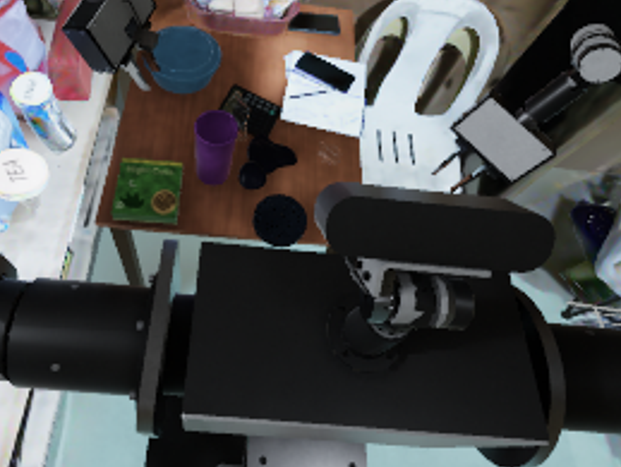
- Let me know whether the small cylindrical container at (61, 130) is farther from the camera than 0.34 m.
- yes
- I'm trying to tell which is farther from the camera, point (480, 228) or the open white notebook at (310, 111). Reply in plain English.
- Of point (480, 228) and the open white notebook at (310, 111), the one with the larger depth is the open white notebook at (310, 111).
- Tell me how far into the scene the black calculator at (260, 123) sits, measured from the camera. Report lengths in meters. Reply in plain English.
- Looking through the camera, the black calculator at (260, 123) is about 1.125 m away.
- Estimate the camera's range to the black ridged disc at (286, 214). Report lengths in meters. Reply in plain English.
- In this image, the depth of the black ridged disc at (286, 214) is roughly 1.033 m.
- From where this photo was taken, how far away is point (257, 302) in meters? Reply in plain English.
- The camera sees point (257, 302) at a depth of 0.465 m.
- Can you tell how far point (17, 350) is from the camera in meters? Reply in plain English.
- Measured from the camera, point (17, 350) is 0.450 m away.
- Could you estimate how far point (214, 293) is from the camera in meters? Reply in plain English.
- From where the picture was taken, point (214, 293) is about 0.458 m away.
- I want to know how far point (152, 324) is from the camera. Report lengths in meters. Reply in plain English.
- In this image, the depth of point (152, 324) is roughly 0.450 m.
